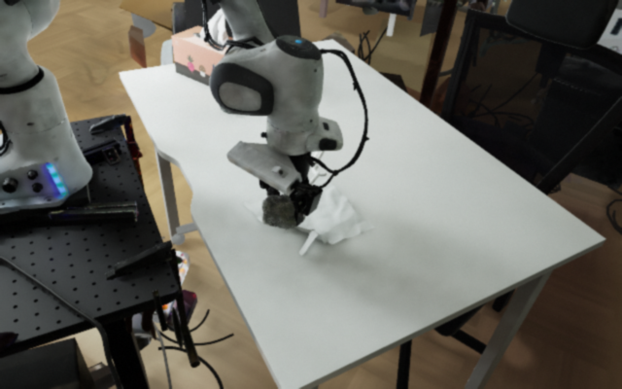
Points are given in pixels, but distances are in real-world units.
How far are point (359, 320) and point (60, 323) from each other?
1.630 feet

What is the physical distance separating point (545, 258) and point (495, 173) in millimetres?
292

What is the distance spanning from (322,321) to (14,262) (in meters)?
0.567

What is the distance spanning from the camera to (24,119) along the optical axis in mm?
828

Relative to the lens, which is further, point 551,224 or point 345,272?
point 551,224

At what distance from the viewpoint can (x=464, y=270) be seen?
959mm

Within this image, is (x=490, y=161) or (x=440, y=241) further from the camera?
(x=490, y=161)

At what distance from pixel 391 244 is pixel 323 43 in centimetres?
105.7

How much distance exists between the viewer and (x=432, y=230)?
1044 millimetres

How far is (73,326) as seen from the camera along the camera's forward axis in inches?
30.22

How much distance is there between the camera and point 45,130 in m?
0.858

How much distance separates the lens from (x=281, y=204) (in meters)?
0.895

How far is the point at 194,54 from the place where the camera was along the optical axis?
144.7 cm

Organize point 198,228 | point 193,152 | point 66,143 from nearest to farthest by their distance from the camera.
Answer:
point 66,143 < point 198,228 < point 193,152

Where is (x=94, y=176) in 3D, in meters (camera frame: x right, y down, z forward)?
(-0.484, -0.040, 1.065)

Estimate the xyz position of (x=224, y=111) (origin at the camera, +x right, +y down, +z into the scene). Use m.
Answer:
(-0.246, -0.238, 1.363)

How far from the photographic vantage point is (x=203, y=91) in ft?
4.774
